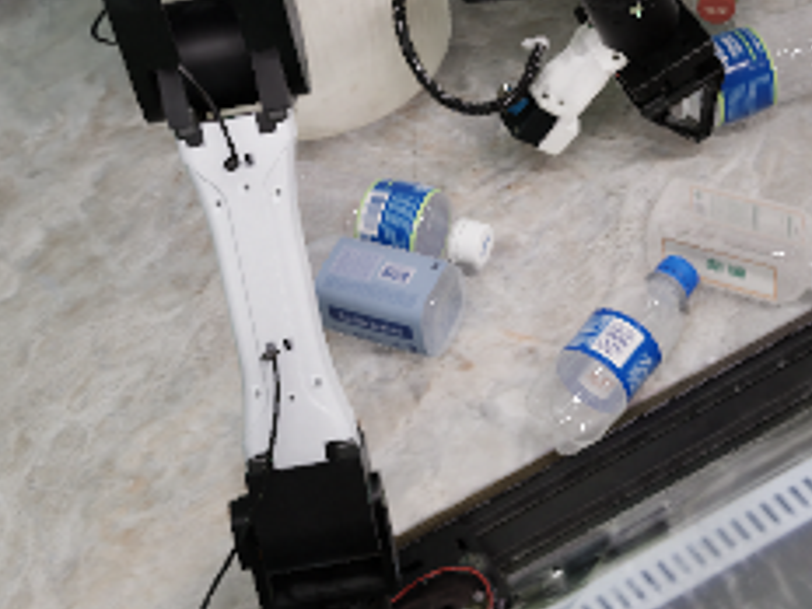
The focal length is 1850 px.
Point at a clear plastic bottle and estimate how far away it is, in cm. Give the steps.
Position in the image: (761, 71)
Opposite edges: (769, 21), (795, 97)
Size in pixels = sqrt((795 - 769)^2 + (97 - 21)^2) = 80 px
Real size ≈ 5.9 cm
Distance from the camera = focal length * real size / size in pixels = 1850 * 5.9 / 80 = 136.4 cm
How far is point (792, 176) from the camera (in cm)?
132.8
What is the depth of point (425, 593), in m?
1.14
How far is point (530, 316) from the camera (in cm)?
128.6
